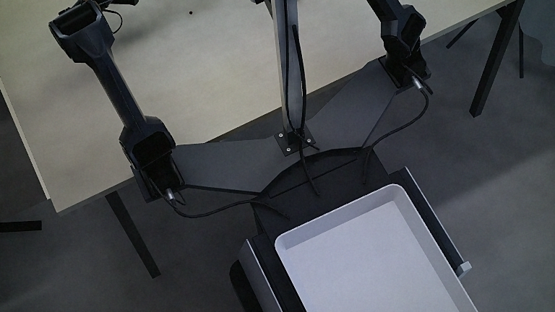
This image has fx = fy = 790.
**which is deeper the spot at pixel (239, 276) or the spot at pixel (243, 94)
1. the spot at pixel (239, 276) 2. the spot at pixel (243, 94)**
1.

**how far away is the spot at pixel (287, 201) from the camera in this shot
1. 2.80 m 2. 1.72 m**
2.

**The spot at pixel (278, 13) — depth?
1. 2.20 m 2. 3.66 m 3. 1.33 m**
3.

